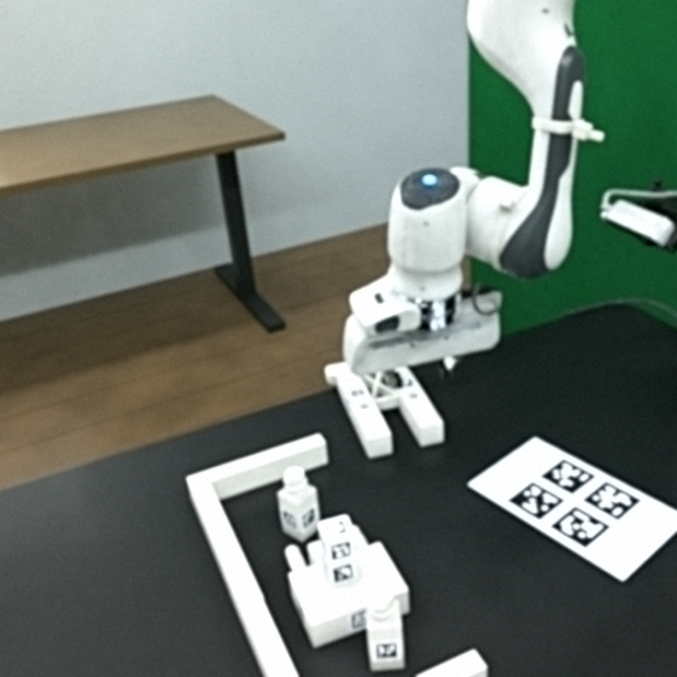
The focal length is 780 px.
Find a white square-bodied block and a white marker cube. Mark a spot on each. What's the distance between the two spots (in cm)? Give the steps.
White square-bodied block: pixel (296, 494), depth ≈ 85.8 cm
White marker cube: pixel (351, 575), depth ≈ 77.3 cm
Difference in the image plane ≈ 8.7 cm
Depth difference = 85.8 - 77.3 = 8.5 cm
Distance = √(difference in the image plane² + depth difference²) = √(8.7² + 8.5²) = 12.2 cm
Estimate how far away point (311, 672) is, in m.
0.727
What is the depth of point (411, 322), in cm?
92.6
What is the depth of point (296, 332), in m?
2.845
